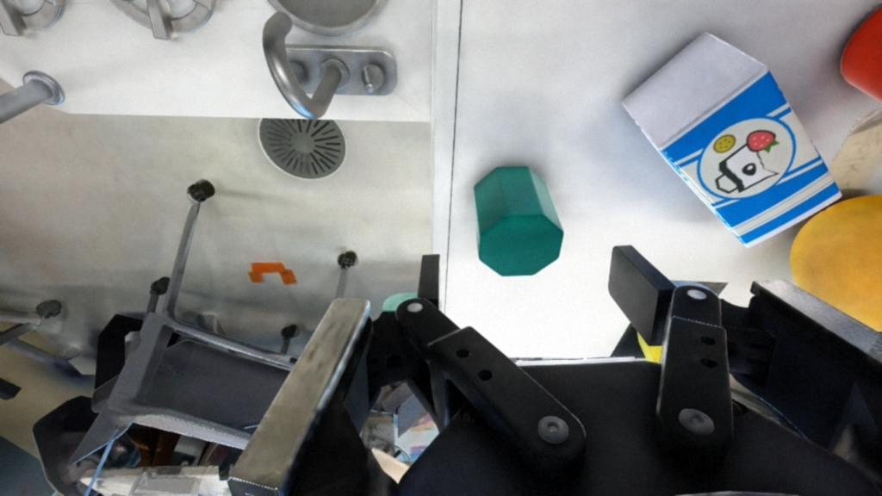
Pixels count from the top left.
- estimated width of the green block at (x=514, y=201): 4 cm.
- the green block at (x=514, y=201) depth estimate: 18 cm.
